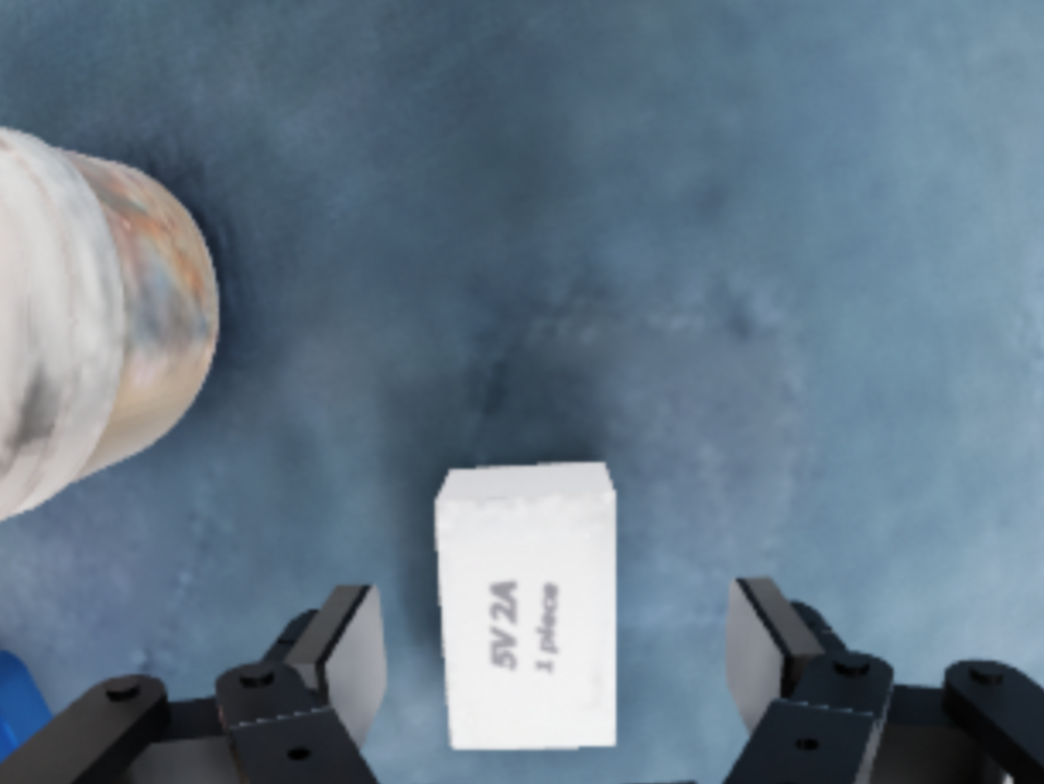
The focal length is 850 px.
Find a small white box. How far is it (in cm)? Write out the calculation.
Location: (501, 679)
Edge pixels: (523, 466), (533, 745)
Apparent size = √((533 - 523)² + (745 - 466)²) = 279 px
True size ≈ 6.2 cm
Depth = focal length · true size / apparent size = 850 · 6.2 / 279 = 18.9 cm
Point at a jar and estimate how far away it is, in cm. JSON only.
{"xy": [169, 299], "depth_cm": 14.9}
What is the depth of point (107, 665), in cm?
20.3
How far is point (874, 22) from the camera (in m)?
0.179
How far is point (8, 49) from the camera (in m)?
0.167
